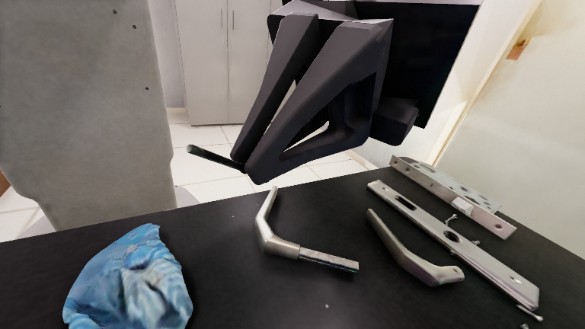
sensor-to-metal lock plate @ [513, 280] distance (metres) = 0.192
farther from lens, the bent handle @ [428, 277] or point [267, 102] = bent handle @ [428, 277]
straight-line distance the metal lock plate @ [513, 280] to point [525, 130] (metres) = 0.853
measured depth of point [1, 296] (metres) = 0.132
camera range gap point [190, 268] over point [359, 91] (metres) = 0.060
point [548, 16] depth from viewpoint (metres) = 0.593
distance camera to point [476, 167] (metres) = 0.826
